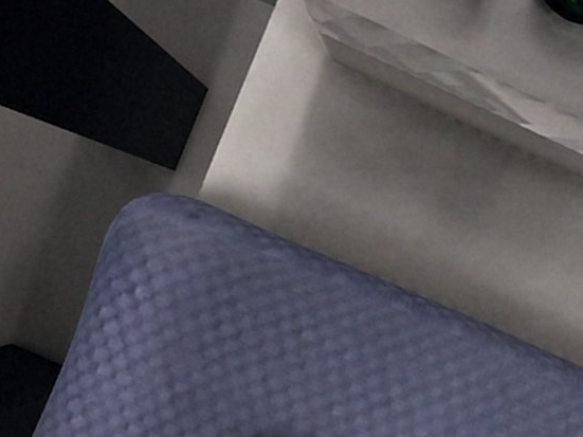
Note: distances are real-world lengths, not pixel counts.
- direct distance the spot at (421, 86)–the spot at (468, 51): 0.040 m
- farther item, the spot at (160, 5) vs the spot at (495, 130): the spot at (160, 5)
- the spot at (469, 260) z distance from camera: 0.223 m
